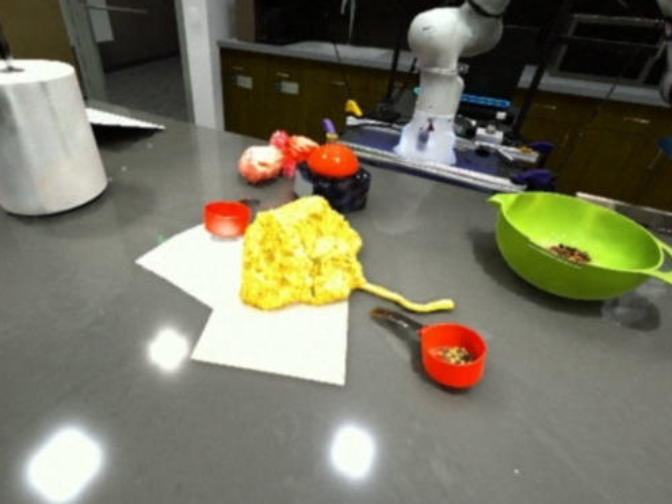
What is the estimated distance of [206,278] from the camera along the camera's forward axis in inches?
18.53

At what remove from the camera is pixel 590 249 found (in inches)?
23.37

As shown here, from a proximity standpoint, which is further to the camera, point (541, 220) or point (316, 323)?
point (541, 220)

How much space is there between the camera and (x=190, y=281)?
0.46m

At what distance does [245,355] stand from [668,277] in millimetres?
490

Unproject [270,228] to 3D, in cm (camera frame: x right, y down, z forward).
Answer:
(-9.3, -3.3, 46.0)

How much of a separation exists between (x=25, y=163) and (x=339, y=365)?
539 millimetres

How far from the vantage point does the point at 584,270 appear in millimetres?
460

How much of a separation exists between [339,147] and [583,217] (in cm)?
39.8

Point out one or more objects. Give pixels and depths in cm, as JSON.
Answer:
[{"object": "lime green bowl", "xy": [553, 221], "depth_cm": 61.6}, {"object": "white rectangular sheet", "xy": [282, 329], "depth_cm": 42.3}, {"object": "orange-red measuring cup", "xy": [434, 335], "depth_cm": 42.4}]

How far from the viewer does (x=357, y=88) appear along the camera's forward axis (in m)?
2.27

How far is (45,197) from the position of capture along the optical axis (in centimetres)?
50.7

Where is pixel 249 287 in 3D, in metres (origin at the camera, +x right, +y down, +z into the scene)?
(-0.112, 0.043, 0.432)

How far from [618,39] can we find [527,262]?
6.845 ft

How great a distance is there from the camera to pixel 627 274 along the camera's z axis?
455 mm

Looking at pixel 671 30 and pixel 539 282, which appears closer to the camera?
pixel 539 282

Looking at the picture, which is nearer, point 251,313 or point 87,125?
point 251,313

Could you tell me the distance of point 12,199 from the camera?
49.6 centimetres
